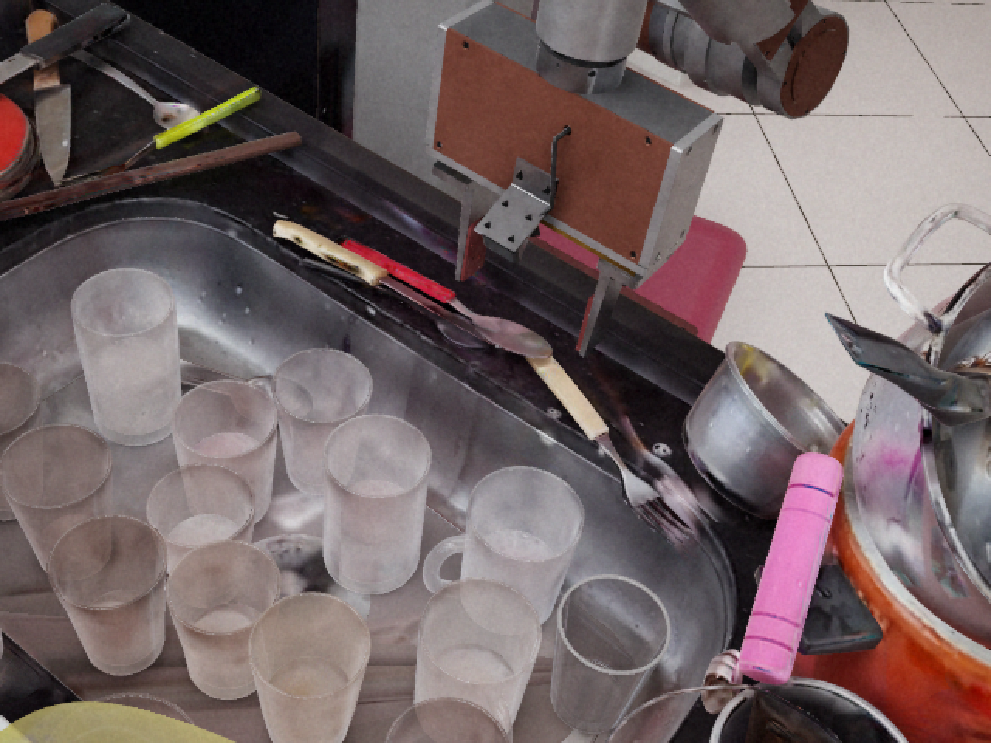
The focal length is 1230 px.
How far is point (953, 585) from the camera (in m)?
0.538
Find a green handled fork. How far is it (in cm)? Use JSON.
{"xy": [256, 93], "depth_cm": 99.3}
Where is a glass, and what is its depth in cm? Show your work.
Pixel: (95, 581)
Edges: (106, 513), (106, 673)
Size in pixels = 673 - 513 = 160 px
True size ≈ 10.7 cm
Distance from the camera = focal length * true size / size in pixels = 1230 * 10.7 / 160 = 82.3 cm
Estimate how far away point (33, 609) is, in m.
0.823
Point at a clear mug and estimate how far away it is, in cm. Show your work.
Pixel: (525, 547)
Edges: (466, 522), (569, 562)
Size in pixels = sqrt((569 - 466)^2 + (562 - 522)^2) = 110 px
True size ≈ 7.3 cm
Distance from the camera = focal length * true size / size in pixels = 1230 * 7.3 / 110 = 81.6 cm
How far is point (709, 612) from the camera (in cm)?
79.6
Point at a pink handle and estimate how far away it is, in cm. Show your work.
Pixel: (779, 613)
Edges: (760, 682), (822, 453)
Size in pixels = sqrt((822 - 760)^2 + (682 - 453)^2) = 237 px
True size ≈ 11.2 cm
Distance from the camera = focal length * true size / size in pixels = 1230 * 11.2 / 237 = 58.1 cm
